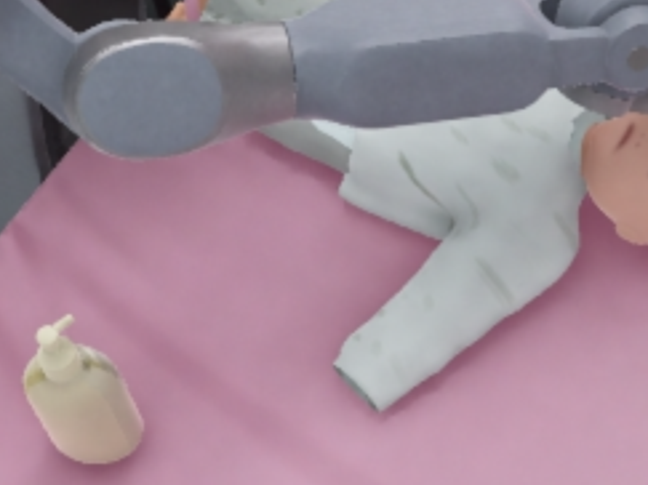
**Question:** The spot at (545, 206) is less than 3 m from camera, true? (yes/no)
**Answer:** yes

**Question:** What distance is the spot at (441, 235) from the camera at? Use meters.
**Answer:** approx. 1.58 m

**Question:** Measure the straight-line distance from the spot at (441, 235) to the spot at (561, 14). Use meters.
**Answer:** approx. 0.24 m

**Question:** Depth of the cream pump bottle at (94, 398) from the viewer? Use meters.
**Answer:** approx. 1.44 m

**Question:** How far does the spot at (134, 425) sit from the cream pump bottle at (94, 398)? Use meters.
**Answer:** approx. 0.07 m

**Question:** Estimate, in the real 3D scene, the distance from the spot at (545, 206) to the spot at (428, 326). Use meters.
**Answer:** approx. 0.13 m

